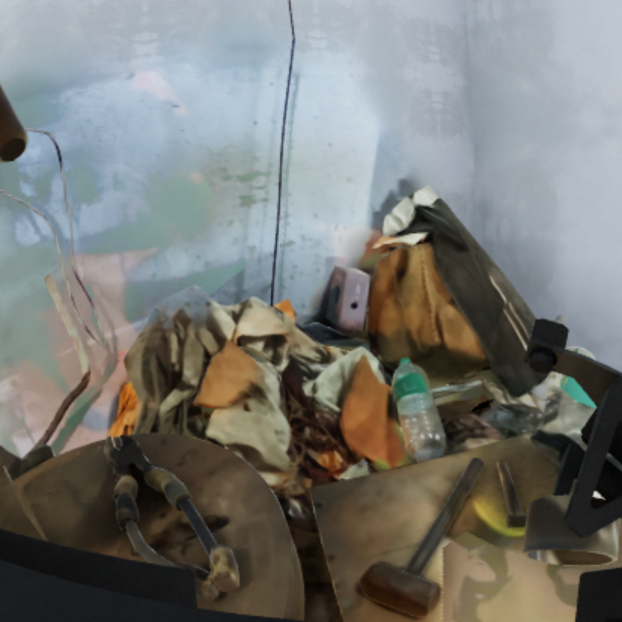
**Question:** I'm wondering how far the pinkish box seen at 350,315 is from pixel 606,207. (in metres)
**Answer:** around 0.889 m

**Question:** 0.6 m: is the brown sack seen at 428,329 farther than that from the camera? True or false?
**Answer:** true

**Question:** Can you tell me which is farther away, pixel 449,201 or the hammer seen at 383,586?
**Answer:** pixel 449,201

